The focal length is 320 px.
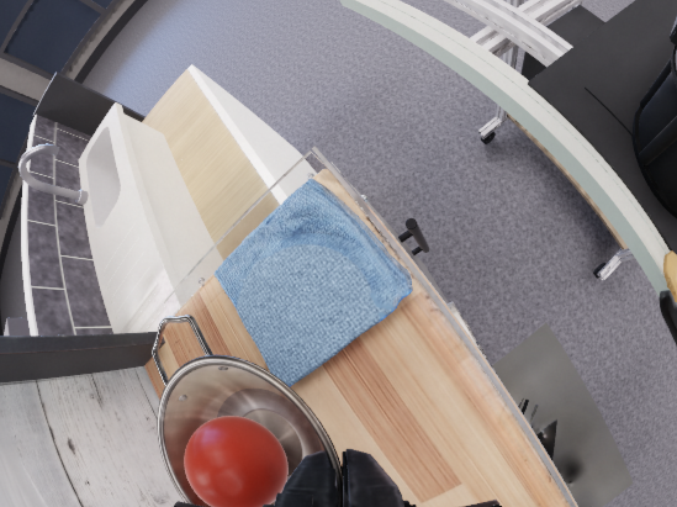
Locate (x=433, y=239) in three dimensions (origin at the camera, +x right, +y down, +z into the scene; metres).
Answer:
(0.235, -0.035, 0.764)

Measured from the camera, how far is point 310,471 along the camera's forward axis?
3.49 inches

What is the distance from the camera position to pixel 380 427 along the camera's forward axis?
0.572 ft

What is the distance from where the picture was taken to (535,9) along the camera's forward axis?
185 millimetres

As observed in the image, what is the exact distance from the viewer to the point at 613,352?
55.3 cm

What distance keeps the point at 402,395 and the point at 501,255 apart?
0.64m

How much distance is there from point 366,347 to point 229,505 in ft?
0.39

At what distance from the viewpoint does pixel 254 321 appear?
20.8 cm

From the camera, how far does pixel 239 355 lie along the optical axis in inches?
8.54

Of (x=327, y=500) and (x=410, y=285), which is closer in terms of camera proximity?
(x=327, y=500)

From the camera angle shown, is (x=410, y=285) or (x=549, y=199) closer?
(x=410, y=285)

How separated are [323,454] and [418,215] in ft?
2.41

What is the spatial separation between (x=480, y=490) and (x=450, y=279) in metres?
0.62

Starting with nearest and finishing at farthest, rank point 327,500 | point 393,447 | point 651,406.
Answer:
point 327,500 < point 393,447 < point 651,406

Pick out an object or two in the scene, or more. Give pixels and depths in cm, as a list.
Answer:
- white cabinet [255, 153]: 38.5 cm
- blue cloth [291, 299]: 20.0 cm

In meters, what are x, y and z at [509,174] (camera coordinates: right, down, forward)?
(0.435, -0.205, 0.713)

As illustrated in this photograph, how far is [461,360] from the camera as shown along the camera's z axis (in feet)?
0.54

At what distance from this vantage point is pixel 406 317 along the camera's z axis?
7.08 inches
